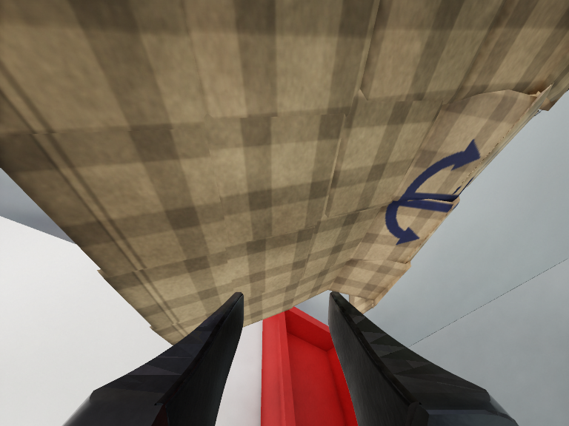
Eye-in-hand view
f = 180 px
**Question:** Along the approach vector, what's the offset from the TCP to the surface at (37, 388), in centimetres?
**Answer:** 5.7 centimetres

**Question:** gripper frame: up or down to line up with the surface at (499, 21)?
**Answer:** Up

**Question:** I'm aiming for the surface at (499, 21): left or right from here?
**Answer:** Right

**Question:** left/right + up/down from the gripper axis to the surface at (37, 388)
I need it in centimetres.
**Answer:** Left: 26.6 centimetres, down: 14.3 centimetres

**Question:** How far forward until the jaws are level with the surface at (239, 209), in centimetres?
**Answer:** 0.6 centimetres

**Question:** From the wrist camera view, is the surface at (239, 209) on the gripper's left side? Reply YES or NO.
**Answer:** YES

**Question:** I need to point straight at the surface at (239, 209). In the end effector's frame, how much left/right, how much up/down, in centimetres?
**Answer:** Left: 2.8 centimetres, up: 6.0 centimetres

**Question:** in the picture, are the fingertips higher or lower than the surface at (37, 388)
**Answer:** Higher

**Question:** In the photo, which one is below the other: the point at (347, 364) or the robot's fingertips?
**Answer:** The point at (347, 364)

